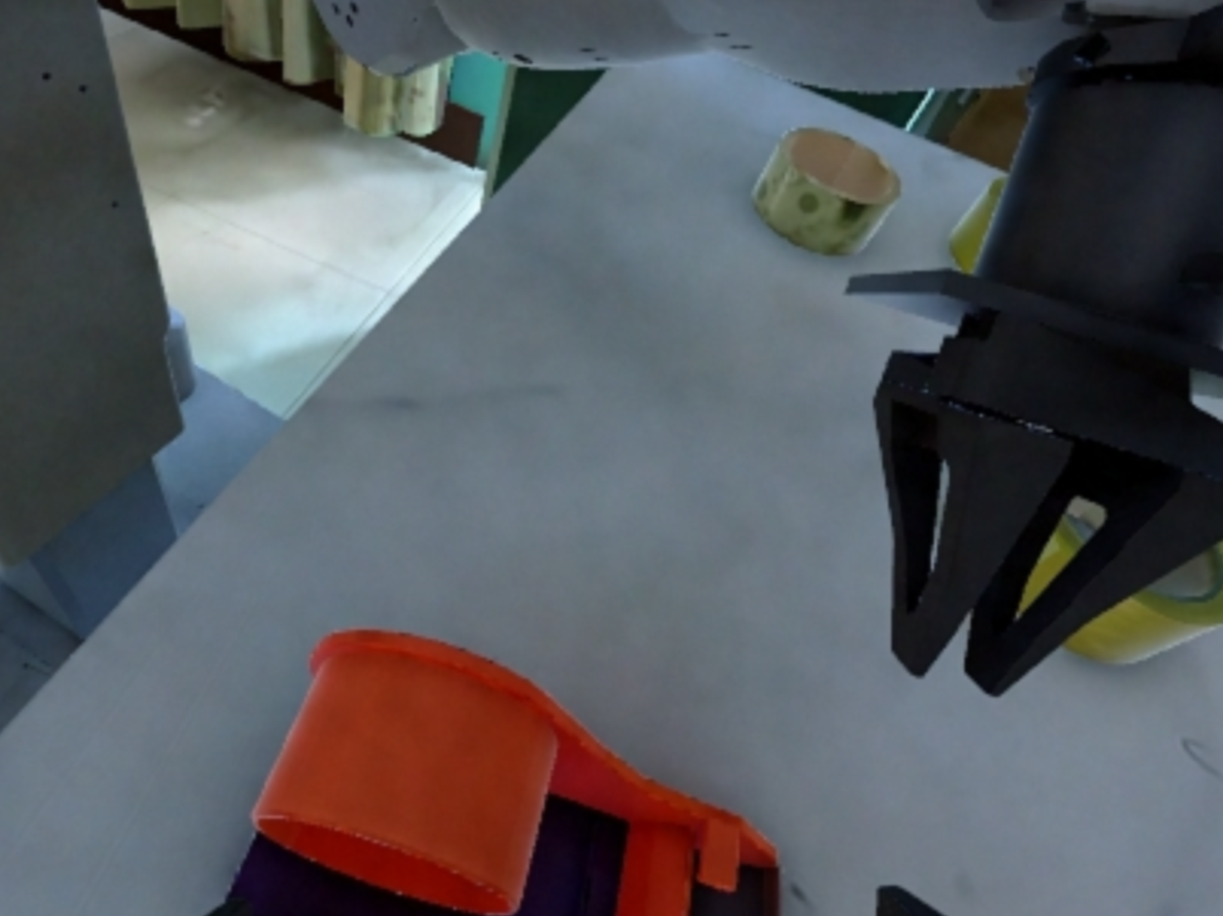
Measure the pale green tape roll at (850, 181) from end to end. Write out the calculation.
True size: about 8.6 cm
Opposite edges: (770, 162), (881, 223)
Size in pixels = sqrt((881 - 770)^2 + (223 - 162)^2) = 127 px
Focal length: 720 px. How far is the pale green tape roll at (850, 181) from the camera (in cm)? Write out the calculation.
Distance from the camera = focal length * true size / size in pixels = 720 * 8.6 / 127 = 48.8 cm
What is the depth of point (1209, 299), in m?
0.162
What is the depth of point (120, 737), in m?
0.231
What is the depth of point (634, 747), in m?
0.265
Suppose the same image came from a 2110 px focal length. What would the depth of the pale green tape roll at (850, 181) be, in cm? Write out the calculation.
Distance from the camera = focal length * true size / size in pixels = 2110 * 8.6 / 127 = 142.9 cm
